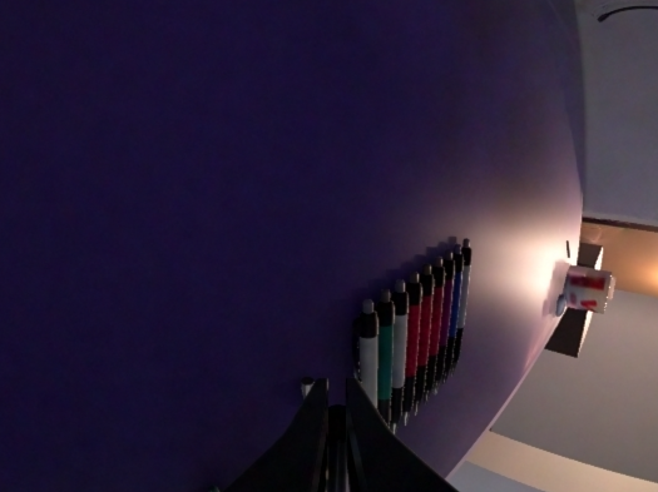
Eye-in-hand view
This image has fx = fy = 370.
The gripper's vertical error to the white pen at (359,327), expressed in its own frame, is 4.9 cm down.
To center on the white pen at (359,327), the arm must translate right.
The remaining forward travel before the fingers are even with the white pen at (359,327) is 10.5 cm.
